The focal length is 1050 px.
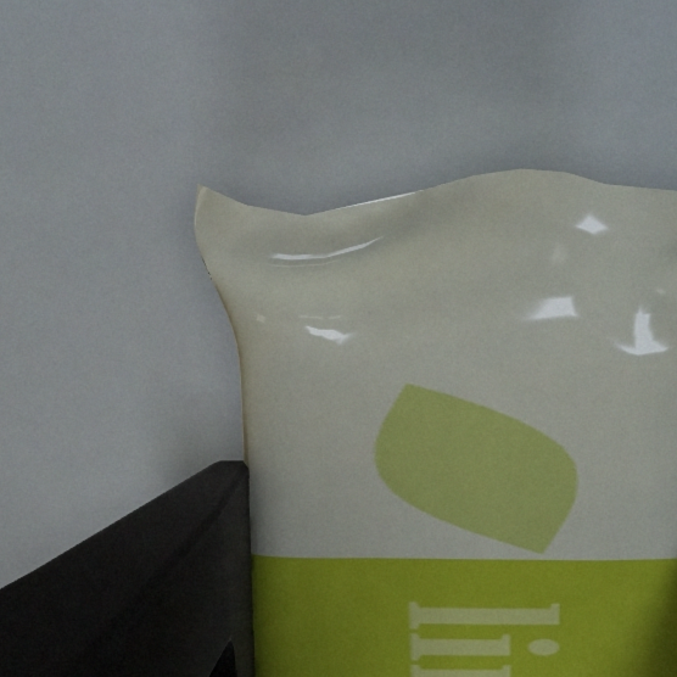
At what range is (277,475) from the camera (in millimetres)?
77

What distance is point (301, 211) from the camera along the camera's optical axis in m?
0.12

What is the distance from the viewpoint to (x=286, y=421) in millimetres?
76

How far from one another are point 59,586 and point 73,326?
76 millimetres

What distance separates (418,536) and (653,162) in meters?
0.06

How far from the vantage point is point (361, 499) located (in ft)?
0.25

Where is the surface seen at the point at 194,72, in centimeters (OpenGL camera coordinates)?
(-1.6, 2.9, -11.6)

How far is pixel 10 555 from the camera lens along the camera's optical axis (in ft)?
0.42

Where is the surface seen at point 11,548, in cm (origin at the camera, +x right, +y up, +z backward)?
(-3.9, -2.5, -12.8)

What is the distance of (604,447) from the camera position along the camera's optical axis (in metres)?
0.07

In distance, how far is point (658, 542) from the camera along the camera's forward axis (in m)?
0.08

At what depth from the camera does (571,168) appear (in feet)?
0.38

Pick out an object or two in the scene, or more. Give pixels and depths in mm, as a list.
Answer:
- little green sweet (398, 410): 76 mm

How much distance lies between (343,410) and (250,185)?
4.9 cm

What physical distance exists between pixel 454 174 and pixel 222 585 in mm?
65
